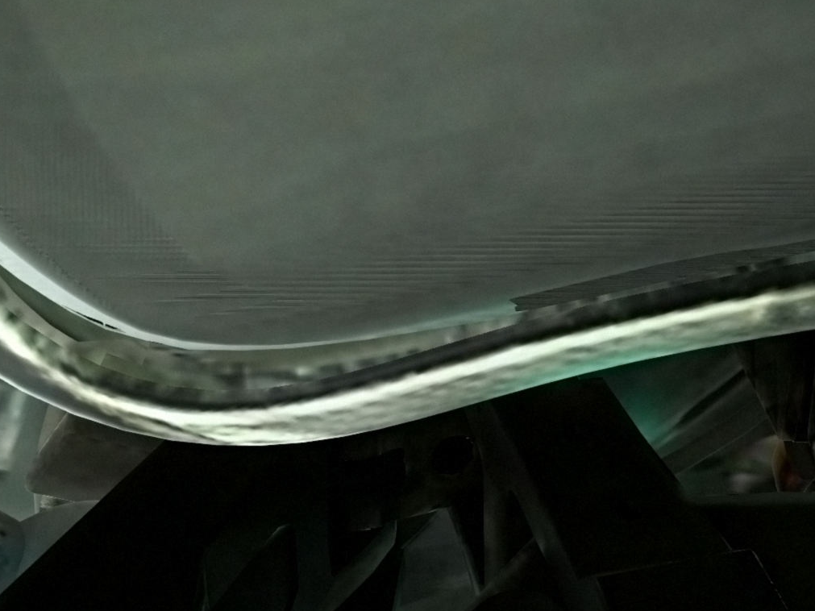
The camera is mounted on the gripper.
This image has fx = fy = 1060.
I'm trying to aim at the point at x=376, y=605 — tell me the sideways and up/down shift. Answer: You'd go 4 centimetres left and 9 centimetres down.
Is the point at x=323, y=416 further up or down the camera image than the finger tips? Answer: In the camera image, the point at x=323, y=416 appears further down.
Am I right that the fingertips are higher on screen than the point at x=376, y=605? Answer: Yes.
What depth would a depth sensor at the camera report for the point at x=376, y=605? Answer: Roughly 22 centimetres from the viewpoint.
